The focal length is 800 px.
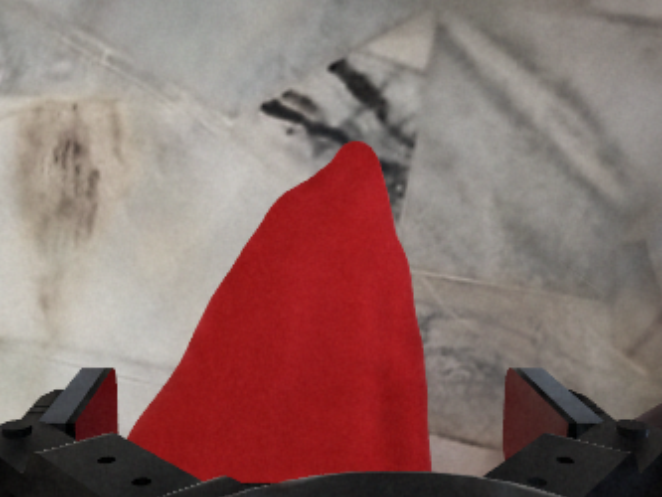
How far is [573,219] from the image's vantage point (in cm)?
77.4

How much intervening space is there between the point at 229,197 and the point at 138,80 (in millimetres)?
170

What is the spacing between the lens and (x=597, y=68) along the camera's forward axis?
0.808 metres

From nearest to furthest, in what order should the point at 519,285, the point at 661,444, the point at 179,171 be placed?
the point at 661,444, the point at 519,285, the point at 179,171

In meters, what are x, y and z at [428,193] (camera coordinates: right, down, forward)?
(0.094, -0.053, 0.792)

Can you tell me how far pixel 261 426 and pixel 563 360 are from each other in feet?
1.828

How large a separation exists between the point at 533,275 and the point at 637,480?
2.173 feet

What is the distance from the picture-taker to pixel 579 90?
80.4 centimetres

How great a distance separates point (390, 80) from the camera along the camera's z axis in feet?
2.706

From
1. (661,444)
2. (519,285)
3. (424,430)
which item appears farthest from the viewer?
(519,285)

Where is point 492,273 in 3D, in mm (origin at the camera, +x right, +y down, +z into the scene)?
(150, 24, 768)

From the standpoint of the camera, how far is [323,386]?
231mm

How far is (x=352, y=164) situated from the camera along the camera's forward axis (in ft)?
0.787

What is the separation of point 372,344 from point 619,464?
122mm

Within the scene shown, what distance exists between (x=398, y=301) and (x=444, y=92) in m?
0.615

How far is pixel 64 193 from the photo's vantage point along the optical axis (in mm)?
828

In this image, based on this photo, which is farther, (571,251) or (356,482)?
(571,251)

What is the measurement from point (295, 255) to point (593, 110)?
0.628 m

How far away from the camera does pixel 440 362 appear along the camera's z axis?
75.2 centimetres

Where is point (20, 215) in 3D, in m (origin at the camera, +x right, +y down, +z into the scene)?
(-0.326, -0.035, 0.826)

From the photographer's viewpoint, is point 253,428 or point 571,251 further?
point 571,251

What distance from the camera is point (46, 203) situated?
2.713 feet
